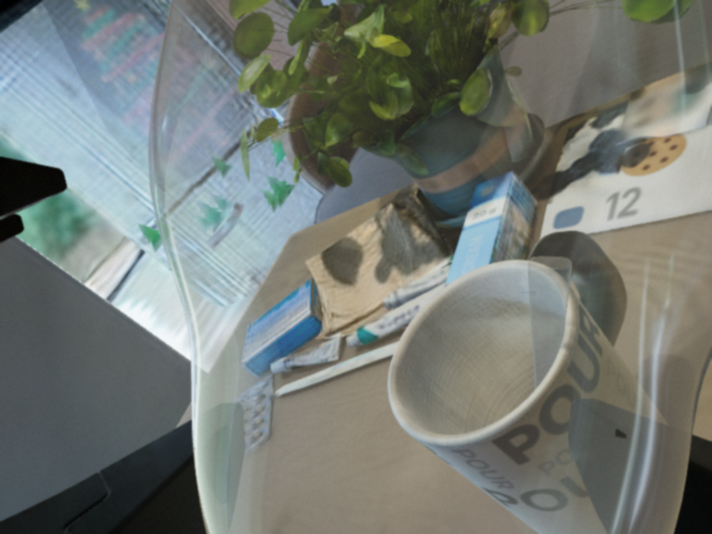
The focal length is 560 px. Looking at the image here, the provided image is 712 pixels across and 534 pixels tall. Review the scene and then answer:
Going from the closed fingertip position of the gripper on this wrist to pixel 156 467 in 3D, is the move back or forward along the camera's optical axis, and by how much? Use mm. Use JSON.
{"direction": "back", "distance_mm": 35}

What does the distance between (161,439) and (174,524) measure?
16mm

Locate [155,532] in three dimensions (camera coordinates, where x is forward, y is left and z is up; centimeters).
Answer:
(6.7, 2.4, -3.2)

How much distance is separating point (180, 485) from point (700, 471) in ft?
0.22

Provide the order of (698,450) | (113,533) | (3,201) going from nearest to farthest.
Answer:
1. (113,533)
2. (698,450)
3. (3,201)

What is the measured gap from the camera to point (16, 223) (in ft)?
1.13

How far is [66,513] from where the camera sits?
0.06m

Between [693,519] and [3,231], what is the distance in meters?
0.37

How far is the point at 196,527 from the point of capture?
0.261 ft

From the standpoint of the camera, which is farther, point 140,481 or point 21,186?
point 21,186

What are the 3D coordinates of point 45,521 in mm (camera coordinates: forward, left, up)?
(60, 33, -27)

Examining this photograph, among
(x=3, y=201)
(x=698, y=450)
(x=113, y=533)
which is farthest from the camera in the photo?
(x=3, y=201)

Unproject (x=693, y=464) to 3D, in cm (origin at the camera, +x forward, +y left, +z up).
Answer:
(7.5, -4.5, -2.6)

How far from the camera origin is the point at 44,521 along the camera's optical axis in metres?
0.06

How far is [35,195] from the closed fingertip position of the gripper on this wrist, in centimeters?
23.4

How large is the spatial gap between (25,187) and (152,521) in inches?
9.67

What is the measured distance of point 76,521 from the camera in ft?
0.20

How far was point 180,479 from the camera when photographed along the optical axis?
74mm

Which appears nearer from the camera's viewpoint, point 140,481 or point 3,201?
point 140,481

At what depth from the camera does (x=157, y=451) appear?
0.263 ft

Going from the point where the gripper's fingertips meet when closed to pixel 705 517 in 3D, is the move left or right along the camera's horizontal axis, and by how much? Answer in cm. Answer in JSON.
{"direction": "right", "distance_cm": 3.8}

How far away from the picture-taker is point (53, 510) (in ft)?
0.20

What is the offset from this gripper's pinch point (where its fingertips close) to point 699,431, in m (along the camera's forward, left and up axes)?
(0.169, -0.163, -0.051)

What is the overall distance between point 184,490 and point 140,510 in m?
0.01

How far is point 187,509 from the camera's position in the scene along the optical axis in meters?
0.08

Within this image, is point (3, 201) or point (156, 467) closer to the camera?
point (156, 467)
